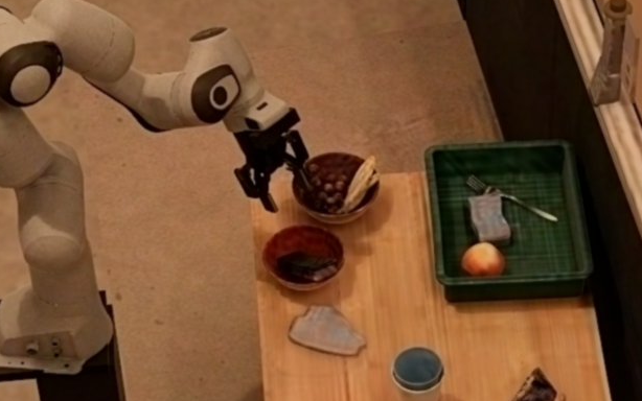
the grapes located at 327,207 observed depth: 4.6 m.
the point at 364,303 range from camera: 4.5 m.
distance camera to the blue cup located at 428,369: 4.2 m.
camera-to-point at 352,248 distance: 4.5 m.
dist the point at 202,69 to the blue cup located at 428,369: 0.6 m.
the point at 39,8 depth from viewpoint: 4.0 m.
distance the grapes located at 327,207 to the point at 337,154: 0.1 m.
